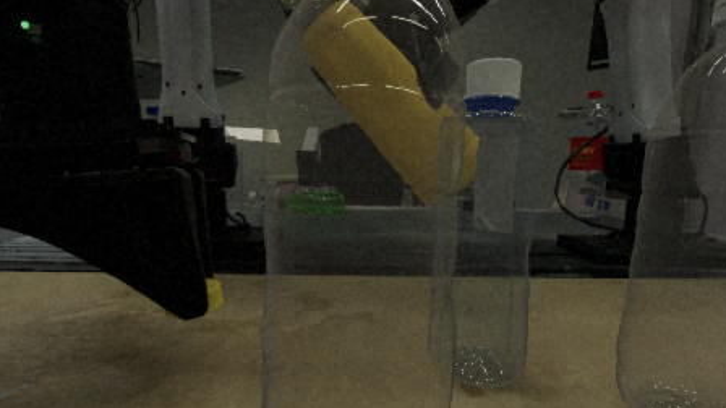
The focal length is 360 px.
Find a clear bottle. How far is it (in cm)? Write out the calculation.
Pixel: (347, 326)
Endpoints: (264, 206), (456, 208)
Apparent size = sqrt((456 - 264)**2 + (208 - 206)**2) = 192 px
True size ~ 5.0 cm
Depth = focal length * true size / apparent size = 360 * 5.0 / 192 = 9.4 cm
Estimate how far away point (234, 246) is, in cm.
44.5
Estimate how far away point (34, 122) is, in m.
0.15
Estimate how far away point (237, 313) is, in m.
0.30
